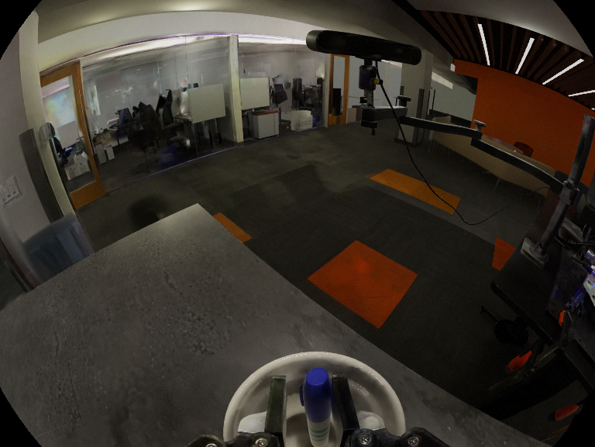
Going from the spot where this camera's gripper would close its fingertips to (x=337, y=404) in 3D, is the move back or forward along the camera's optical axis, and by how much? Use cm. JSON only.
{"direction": "back", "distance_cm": 2.3}

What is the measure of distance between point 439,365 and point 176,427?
1.41 m

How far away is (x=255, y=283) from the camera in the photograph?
34.6cm

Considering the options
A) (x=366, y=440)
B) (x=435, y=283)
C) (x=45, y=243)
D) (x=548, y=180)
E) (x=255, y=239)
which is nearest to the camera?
(x=366, y=440)

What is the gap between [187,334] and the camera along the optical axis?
0.870 feet

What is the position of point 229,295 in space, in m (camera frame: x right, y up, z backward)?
(-0.100, -0.106, -0.326)

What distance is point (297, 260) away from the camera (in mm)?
1775

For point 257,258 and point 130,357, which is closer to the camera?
point 130,357

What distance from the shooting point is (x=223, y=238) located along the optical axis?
436mm

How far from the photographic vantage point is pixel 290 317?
0.977 feet

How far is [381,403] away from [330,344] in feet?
0.56

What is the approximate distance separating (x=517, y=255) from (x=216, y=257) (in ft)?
2.18

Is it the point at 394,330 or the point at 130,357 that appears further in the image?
the point at 394,330

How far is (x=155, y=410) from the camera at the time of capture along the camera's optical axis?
0.565 ft

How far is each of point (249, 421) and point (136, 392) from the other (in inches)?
9.45

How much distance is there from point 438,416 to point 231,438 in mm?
241

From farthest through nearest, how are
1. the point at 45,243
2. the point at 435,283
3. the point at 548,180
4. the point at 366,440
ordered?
the point at 435,283 > the point at 45,243 > the point at 548,180 > the point at 366,440

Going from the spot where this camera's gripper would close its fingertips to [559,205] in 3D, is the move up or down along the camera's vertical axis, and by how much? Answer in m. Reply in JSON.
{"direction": "up", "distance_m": 0.129}

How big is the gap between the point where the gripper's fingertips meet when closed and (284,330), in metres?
0.18

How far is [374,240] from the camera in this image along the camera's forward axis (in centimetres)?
196.0

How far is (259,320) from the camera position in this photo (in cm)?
29.2

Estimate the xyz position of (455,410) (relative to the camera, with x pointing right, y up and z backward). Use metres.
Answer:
(0.185, -0.219, -0.165)

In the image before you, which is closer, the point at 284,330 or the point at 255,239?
the point at 284,330

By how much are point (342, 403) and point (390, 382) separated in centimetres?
19.0

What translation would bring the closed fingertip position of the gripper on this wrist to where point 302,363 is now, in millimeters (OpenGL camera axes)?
(-3, 8, -14)

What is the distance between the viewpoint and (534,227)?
46.7 centimetres

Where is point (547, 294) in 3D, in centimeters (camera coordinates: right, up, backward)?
(52.9, -15.0, -27.3)
